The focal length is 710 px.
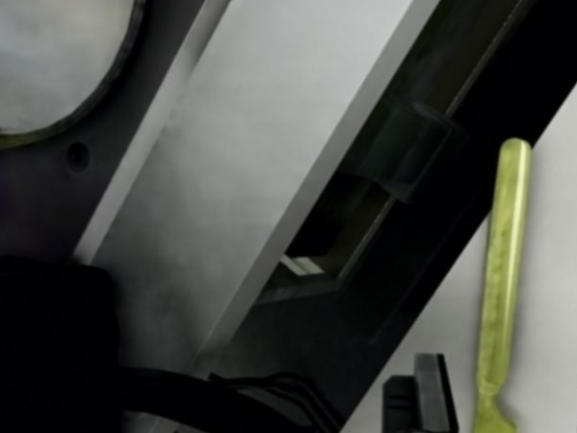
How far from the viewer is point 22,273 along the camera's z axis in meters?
0.340

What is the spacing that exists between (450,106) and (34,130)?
2.161 feet

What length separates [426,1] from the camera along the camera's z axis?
1.013 feet

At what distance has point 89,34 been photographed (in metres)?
0.320

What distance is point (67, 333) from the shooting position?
1.079 feet

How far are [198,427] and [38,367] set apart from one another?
7.6 cm

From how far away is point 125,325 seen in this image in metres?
0.370

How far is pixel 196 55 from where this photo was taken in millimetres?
346

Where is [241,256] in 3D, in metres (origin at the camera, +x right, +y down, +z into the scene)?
(-0.021, 0.019, 0.338)

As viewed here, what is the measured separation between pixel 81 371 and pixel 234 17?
0.563ft

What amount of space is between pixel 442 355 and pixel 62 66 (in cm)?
23.0

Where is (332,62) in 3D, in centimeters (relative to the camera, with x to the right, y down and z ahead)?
(2.0, -6.6, 31.6)

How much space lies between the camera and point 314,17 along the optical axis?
1.054 feet

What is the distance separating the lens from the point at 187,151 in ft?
1.158
